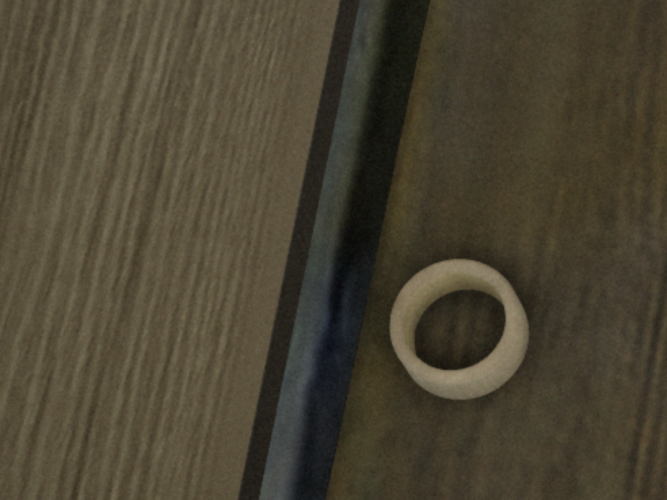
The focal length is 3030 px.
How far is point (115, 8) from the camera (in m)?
0.84
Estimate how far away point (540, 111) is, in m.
0.95
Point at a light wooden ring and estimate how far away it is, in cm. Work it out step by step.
Position in the image: (404, 305)
Edges: (423, 269), (496, 390)
Size in the image = sqrt((496 - 423)**2 + (390 - 269)**2) = 141 px
Physical size ~ 4.3 cm
Depth = focal length * physical size / size in the image = 3030 * 4.3 / 141 = 92.4 cm
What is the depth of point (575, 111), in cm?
94.8
